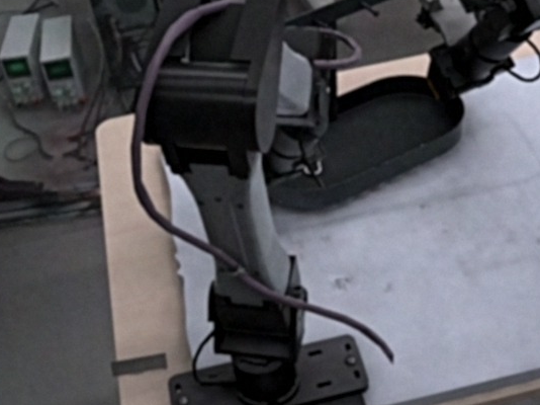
depth check: pixel (x=514, y=125) vs pixel (x=22, y=128), which is farther
pixel (x=22, y=128)
How long would a straight line from pixel (x=348, y=185) to pixel (x=22, y=128) be?
1.452 m
what is distance of pixel (x=348, y=185) to the camera
1.108 m
Pixel (x=268, y=161) and pixel (x=298, y=286): which is further from the camera?
pixel (x=268, y=161)
Find the depth of pixel (x=182, y=316).
1.057 m
Give the depth of pixel (x=77, y=320) relative to the camera.
1.881 m
In the actual world, pixel (x=298, y=286) is how far from pixel (x=268, y=161)?
0.207 m
